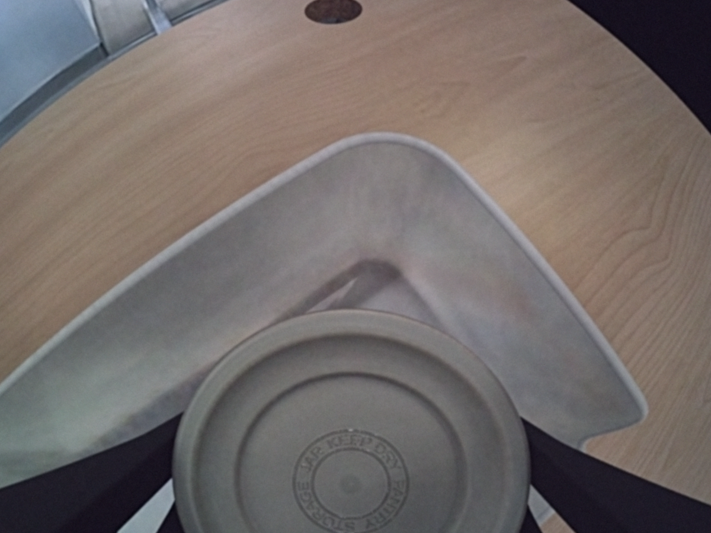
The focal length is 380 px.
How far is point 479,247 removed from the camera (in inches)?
4.46

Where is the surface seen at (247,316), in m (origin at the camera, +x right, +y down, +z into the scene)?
(-0.045, 0.021, 0.153)

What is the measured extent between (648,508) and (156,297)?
0.420ft

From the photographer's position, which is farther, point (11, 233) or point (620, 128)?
point (620, 128)

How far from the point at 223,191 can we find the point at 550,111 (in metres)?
0.229

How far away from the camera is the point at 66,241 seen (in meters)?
0.194

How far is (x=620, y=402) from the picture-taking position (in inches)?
3.41

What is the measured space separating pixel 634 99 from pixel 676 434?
270mm

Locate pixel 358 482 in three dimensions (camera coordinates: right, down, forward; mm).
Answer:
(0, 48, 74)

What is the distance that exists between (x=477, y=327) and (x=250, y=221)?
95 millimetres

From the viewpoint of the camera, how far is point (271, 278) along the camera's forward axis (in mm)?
140

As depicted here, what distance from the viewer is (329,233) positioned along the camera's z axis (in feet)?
0.464

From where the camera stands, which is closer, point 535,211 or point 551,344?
point 551,344

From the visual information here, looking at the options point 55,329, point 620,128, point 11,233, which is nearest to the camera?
point 55,329

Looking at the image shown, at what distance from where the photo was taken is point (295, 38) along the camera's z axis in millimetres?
250

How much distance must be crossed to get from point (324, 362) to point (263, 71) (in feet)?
0.760

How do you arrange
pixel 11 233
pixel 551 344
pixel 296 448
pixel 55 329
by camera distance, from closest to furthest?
pixel 296 448
pixel 551 344
pixel 55 329
pixel 11 233

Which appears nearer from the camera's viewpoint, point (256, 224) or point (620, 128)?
point (256, 224)

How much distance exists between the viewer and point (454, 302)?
5.86 inches

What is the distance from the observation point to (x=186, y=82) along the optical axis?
0.774ft

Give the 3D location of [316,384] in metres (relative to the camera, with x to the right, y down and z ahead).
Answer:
(-0.009, 0.026, 0.081)

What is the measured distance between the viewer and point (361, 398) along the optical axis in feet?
0.262

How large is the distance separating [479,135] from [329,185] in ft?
0.479
